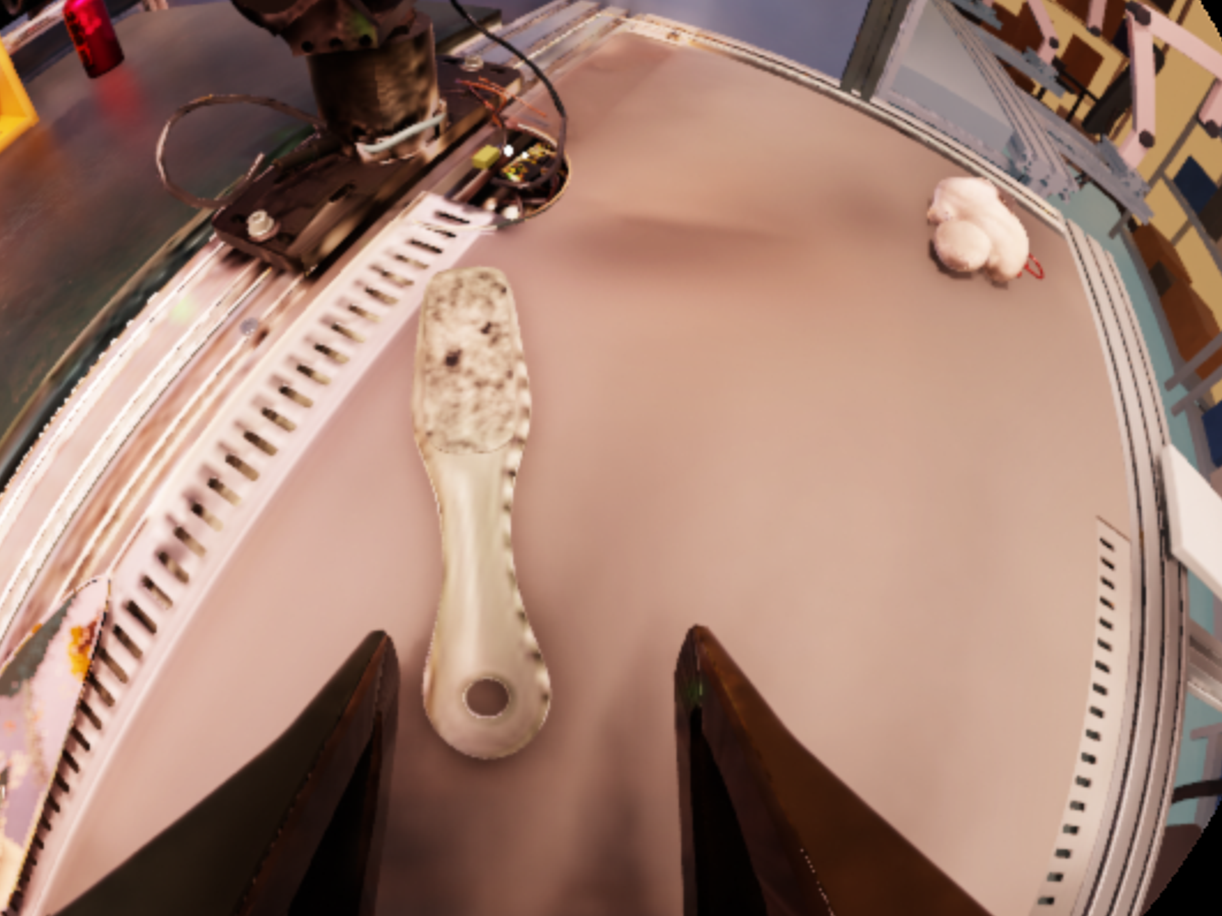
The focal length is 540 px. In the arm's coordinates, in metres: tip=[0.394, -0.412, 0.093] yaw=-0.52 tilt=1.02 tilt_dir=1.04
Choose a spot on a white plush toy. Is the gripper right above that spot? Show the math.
White plush toy: pixel (958, 201)
Spot straight below the gripper: (528, 669)
Offset right in the picture ≈ 0.255 m
Offset up in the picture ≈ 0.229 m
Picture right, in the arm's axes = (cos(yaw), sin(yaw)) = (cos(-0.52), sin(-0.52)) = (0.868, -0.497)
Picture up, in the arm's axes = (-sin(yaw), cos(yaw)) = (0.497, 0.868)
Move = offset right · picture right + offset up · picture up = 0.255 · (0.868, -0.497) + 0.229 · (0.497, 0.868) = (0.335, 0.072) m
Target = tip + move = (0.394, -0.412) + (0.335, 0.072) = (0.729, -0.340) m
Distance to move = √(0.335² + 0.072²) = 0.343 m
Lined up (within 0.02 m)? 0.343 ≥ 0.02, so no
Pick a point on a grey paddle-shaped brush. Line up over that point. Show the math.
Grey paddle-shaped brush: pixel (452, 429)
Spot straight below the gripper: (528, 669)
Offset right in the picture ≈ -0.025 m
Offset up in the picture ≈ 0.072 m
Picture right, in the arm's axes = (cos(yaw), sin(yaw)) = (cos(-0.52), sin(-0.52)) = (0.868, -0.497)
Picture up, in the arm's axes = (-sin(yaw), cos(yaw)) = (0.497, 0.868)
Move = offset right · picture right + offset up · picture up = -0.025 · (0.868, -0.497) + 0.072 · (0.497, 0.868) = (0.014, 0.075) m
Target = tip + move = (0.394, -0.412) + (0.014, 0.075) = (0.408, -0.337) m
Distance to move = √(0.014² + 0.075²) = 0.076 m
Lined up before moving (within 0.02 m)? 0.076 ≥ 0.02, so no
